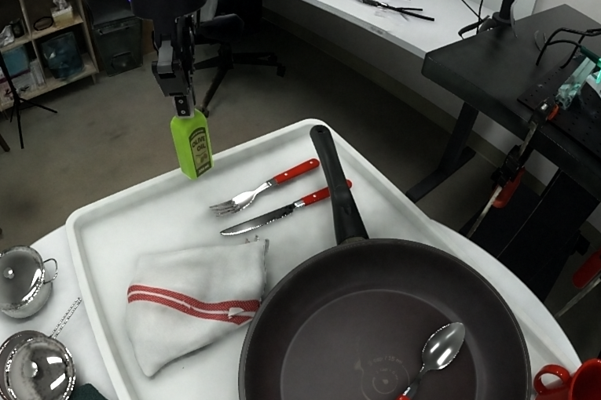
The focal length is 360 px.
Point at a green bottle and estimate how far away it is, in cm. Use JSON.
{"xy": [189, 143], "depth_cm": 42.2}
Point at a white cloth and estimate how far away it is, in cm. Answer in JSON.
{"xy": [192, 303], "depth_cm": 36.1}
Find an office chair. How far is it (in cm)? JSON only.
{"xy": [221, 30], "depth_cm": 172.3}
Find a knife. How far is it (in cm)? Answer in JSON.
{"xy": [321, 193], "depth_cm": 52.3}
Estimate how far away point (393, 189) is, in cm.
51.0
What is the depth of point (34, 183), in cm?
151.7
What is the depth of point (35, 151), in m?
1.69
